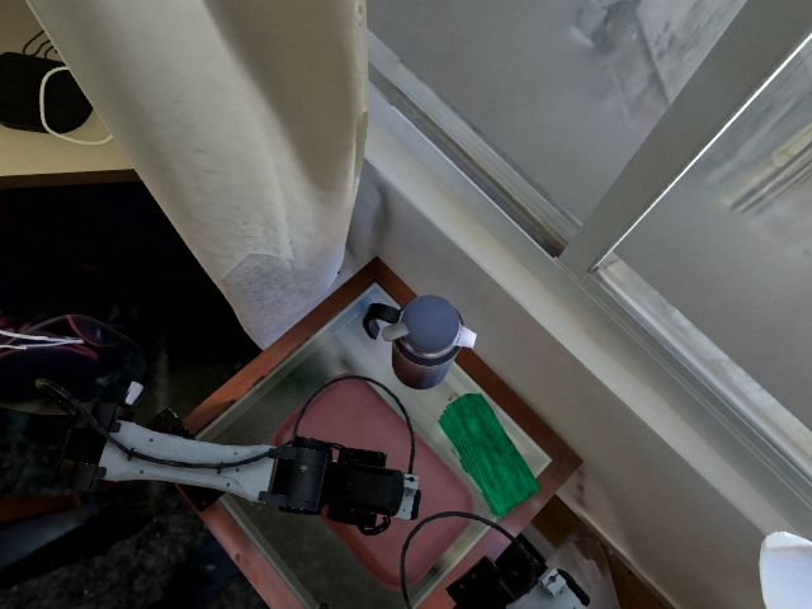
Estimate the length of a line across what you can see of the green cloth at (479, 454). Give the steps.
Real size ~ 10.7 cm
Edges: (461, 466), (508, 436)
Size in pixels = sqrt((508 - 461)**2 + (466 - 436)**2) = 56 px
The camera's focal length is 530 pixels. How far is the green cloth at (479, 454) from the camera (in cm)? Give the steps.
Distance = focal length * real size / size in pixels = 530 * 10.7 / 56 = 101.3 cm
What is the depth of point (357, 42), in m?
0.442
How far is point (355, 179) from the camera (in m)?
0.625
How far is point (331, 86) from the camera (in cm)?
48.9
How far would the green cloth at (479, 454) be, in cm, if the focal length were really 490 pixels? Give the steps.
Distance = focal length * real size / size in pixels = 490 * 10.7 / 56 = 93.6 cm
